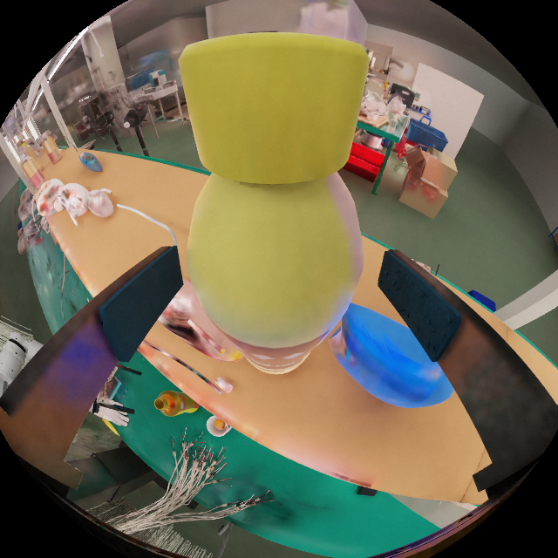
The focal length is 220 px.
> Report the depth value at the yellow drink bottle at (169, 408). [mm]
416 mm.
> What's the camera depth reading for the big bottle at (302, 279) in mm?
51 mm.
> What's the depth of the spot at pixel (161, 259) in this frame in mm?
77 mm.
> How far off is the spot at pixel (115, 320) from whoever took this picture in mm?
49 mm.
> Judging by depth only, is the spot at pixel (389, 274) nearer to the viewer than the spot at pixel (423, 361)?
Yes.
